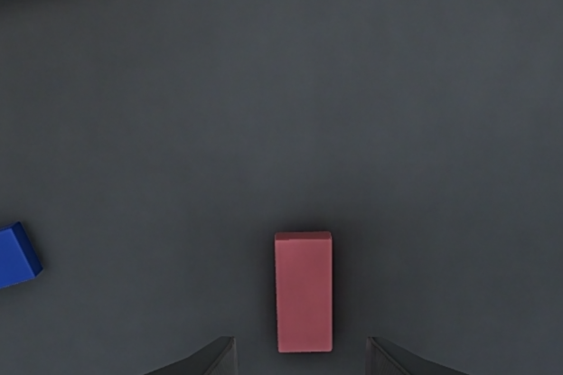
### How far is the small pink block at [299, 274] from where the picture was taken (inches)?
8.0 in

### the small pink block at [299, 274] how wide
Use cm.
1.9 cm

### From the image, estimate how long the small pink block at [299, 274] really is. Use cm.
4.3 cm

